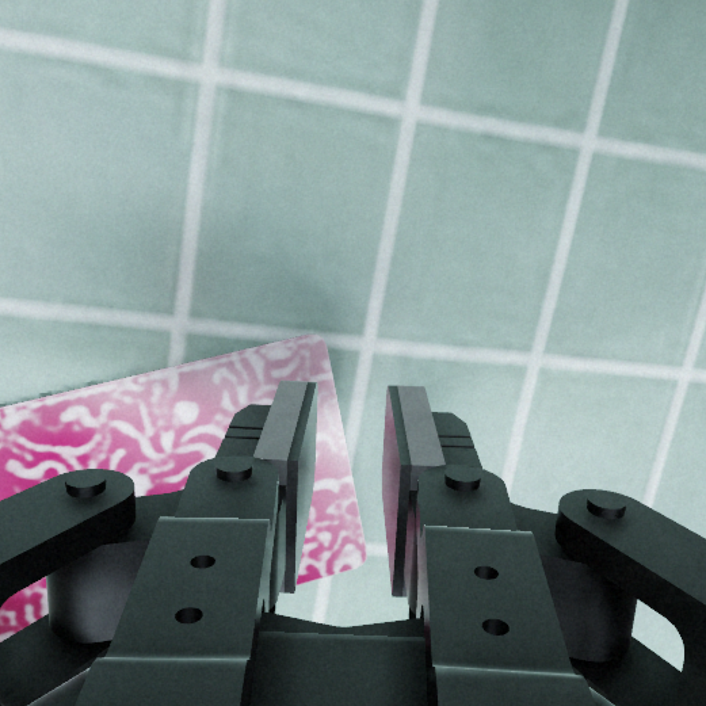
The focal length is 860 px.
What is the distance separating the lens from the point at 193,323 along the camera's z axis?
0.556 ft

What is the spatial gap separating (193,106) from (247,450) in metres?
0.065

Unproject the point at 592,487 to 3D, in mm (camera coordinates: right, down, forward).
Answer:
(57, 32, 202)

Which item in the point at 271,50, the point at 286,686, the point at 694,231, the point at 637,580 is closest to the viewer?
the point at 286,686

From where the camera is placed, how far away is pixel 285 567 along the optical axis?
0.130 m

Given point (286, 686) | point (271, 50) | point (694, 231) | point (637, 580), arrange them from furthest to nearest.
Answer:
point (694, 231), point (271, 50), point (637, 580), point (286, 686)

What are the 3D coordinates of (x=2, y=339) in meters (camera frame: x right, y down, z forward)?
(-0.065, -0.003, 0.162)

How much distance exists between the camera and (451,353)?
0.183 metres

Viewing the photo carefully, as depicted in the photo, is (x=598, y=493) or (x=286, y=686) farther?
(x=598, y=493)

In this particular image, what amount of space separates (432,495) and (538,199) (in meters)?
0.086

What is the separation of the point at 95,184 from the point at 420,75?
64 mm

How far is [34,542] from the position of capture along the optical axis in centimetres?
9.9

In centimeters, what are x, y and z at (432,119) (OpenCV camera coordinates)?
(1.6, -4.5, 16.7)

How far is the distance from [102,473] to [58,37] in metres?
0.081

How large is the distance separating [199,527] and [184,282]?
0.268 feet

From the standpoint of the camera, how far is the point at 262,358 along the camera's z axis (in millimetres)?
173

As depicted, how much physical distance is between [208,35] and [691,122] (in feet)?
0.331

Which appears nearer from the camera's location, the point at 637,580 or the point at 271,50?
the point at 637,580

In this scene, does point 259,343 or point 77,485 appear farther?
point 259,343

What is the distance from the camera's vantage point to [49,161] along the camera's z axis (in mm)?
155

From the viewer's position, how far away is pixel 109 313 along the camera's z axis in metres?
0.166

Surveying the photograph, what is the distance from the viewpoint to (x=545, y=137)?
17.3cm

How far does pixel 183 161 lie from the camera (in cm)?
16.0
